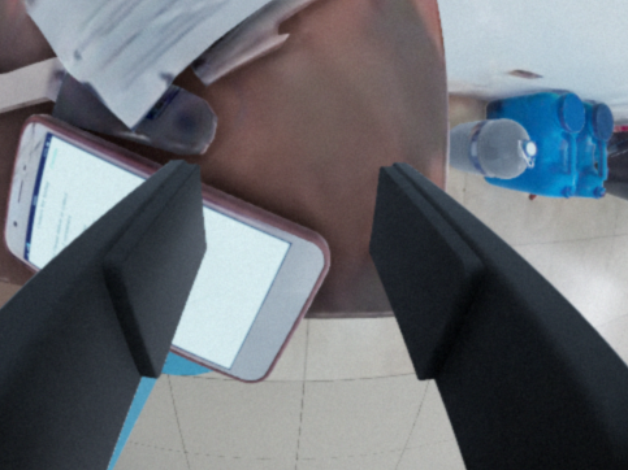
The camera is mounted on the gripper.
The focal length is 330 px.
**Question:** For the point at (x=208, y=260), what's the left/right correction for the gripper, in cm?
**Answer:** 2.9 to the left

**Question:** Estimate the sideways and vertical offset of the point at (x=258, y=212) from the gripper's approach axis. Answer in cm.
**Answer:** 1.0 to the left; 2.0 down

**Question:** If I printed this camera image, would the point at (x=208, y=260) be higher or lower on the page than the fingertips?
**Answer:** lower

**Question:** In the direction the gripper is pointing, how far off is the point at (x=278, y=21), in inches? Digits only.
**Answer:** 2.5

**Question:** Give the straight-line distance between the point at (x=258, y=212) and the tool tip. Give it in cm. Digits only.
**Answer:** 4.6

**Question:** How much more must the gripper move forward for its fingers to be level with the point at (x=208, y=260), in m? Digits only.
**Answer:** 0.035

